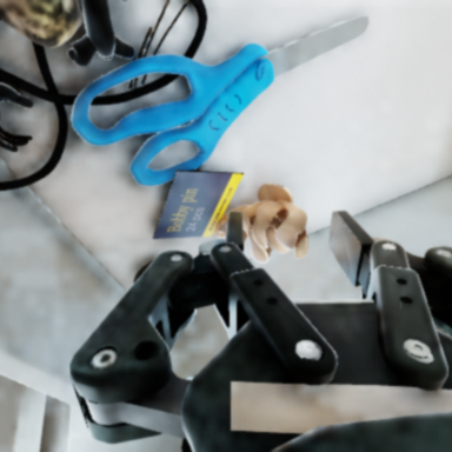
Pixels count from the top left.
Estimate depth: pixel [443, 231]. About 21.1 centimeters
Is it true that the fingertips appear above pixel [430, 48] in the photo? No
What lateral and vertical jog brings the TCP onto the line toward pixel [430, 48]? 7.4 centimeters right; 8.5 centimeters up
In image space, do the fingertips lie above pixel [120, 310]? Yes
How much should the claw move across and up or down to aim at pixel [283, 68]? 0.5 centimeters left; 7.5 centimeters up
